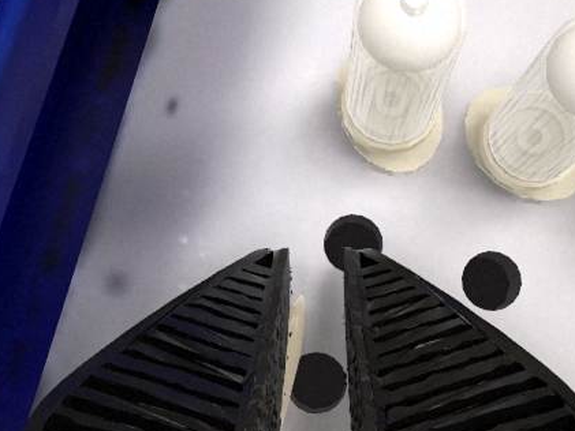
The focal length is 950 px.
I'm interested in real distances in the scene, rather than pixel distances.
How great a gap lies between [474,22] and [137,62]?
0.08 metres

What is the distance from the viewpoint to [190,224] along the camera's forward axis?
0.538ft

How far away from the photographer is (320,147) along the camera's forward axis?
16.5 centimetres

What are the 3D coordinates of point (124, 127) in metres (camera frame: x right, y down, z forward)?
(-0.028, -0.015, 0.167)

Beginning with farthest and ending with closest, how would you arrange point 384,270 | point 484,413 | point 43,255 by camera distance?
point 43,255, point 384,270, point 484,413

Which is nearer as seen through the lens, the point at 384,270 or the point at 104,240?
the point at 384,270

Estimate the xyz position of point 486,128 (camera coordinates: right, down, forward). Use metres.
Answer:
(0.033, -0.015, 0.157)

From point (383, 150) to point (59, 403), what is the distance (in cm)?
7.1

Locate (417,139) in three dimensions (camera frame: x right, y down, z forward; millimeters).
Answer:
(22, -13, 157)

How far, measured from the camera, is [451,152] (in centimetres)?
16.3

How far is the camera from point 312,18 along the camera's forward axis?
168 mm

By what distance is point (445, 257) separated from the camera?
161mm

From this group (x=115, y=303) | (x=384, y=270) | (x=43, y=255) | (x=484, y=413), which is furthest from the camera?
(x=43, y=255)

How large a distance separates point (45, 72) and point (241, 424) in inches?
2.64

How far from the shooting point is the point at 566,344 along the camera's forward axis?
0.519 ft

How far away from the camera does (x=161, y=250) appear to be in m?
0.16

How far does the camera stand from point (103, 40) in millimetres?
213

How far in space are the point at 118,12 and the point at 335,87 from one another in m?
0.07

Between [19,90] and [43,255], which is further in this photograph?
[43,255]

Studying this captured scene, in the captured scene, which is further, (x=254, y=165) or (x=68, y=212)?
(x=68, y=212)

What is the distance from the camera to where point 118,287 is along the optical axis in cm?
16.3

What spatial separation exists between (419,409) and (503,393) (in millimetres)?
12
